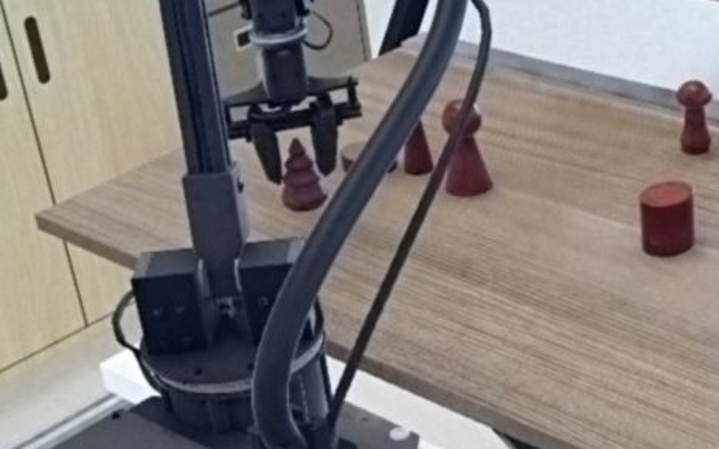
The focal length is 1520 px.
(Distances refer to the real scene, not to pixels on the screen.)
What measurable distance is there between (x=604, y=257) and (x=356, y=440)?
0.829 ft

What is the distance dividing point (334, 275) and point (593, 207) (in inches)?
7.95

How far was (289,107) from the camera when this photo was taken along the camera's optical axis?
3.594ft

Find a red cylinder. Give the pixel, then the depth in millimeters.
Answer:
(656, 201), 1032 millimeters

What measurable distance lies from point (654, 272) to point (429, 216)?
196 mm

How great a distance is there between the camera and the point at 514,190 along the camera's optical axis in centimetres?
116.8

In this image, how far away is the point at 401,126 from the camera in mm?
556

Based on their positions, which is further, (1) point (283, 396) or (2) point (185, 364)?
(2) point (185, 364)

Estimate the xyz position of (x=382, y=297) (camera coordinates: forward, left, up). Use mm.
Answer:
(544, -8, -26)

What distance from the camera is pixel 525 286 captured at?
1033mm

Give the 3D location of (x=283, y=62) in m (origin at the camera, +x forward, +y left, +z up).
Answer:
(1.080, 0.053, 0.113)

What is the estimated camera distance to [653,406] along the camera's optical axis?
884mm

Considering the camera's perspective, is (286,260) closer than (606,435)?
Yes

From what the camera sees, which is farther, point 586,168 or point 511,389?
point 586,168

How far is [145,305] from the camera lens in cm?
81.9

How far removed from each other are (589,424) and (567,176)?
339 millimetres

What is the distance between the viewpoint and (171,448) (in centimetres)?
80.9

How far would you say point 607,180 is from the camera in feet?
3.808
